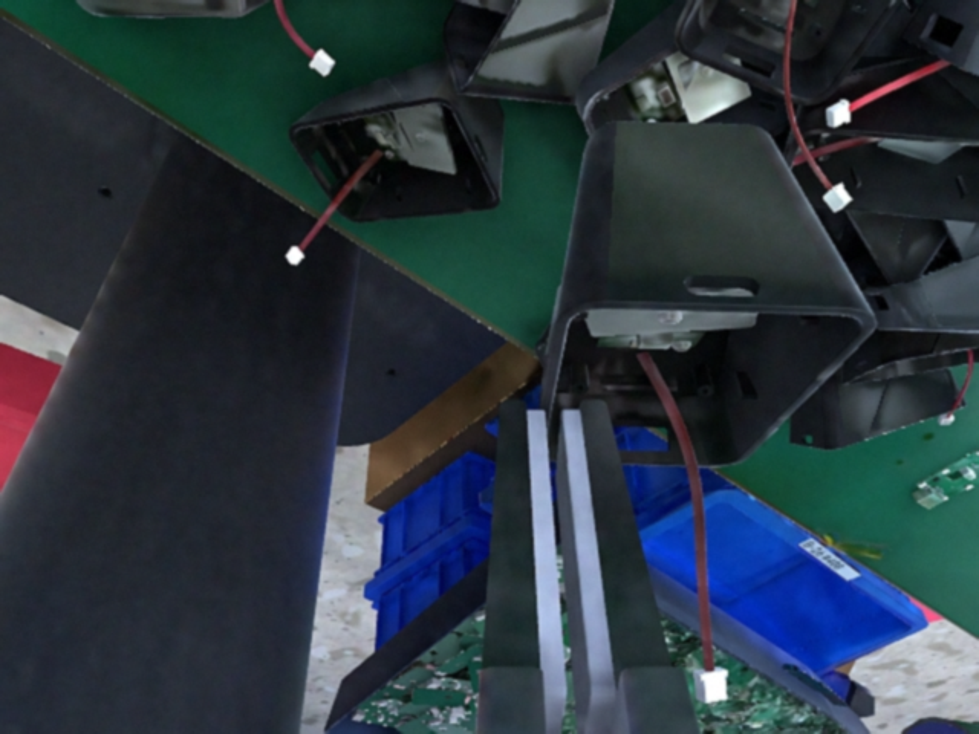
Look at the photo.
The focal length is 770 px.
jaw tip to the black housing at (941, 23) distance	17 cm
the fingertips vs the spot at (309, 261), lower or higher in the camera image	lower
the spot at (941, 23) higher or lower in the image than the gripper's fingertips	higher
